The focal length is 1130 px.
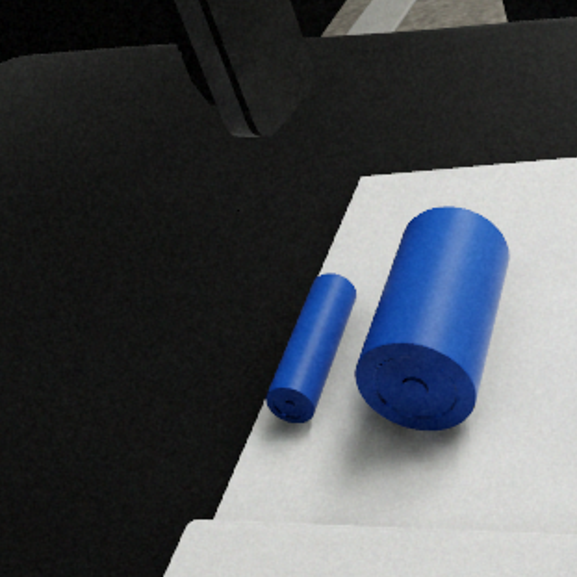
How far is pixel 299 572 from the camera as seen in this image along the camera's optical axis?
0.270 m

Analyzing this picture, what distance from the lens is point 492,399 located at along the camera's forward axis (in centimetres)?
31.0

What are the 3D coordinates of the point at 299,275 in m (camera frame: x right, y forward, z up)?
(0.004, 0.395, 0.005)

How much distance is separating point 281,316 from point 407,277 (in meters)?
0.079

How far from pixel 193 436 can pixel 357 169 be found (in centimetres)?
13.7

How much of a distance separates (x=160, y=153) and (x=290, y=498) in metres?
0.231

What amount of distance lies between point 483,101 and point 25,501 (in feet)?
0.753

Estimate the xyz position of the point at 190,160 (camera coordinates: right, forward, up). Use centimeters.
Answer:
(-4.2, 48.5, 5.5)

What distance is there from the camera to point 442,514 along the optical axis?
0.286 metres

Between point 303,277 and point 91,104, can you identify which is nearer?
point 303,277

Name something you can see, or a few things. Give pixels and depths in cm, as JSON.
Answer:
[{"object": "thin blue rod", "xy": [284, 392], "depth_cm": 32.1}, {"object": "thick blue cylinder", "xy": [396, 364], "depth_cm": 29.6}]

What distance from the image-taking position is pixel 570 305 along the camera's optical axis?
1.079 ft

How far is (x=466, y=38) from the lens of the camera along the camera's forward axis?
492 mm

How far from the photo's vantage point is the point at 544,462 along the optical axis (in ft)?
0.945

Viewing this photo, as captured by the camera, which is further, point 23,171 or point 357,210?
point 23,171

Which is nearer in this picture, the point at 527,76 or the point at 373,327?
the point at 373,327

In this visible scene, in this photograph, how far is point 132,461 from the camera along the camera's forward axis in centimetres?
34.9

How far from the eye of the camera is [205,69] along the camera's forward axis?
194 mm
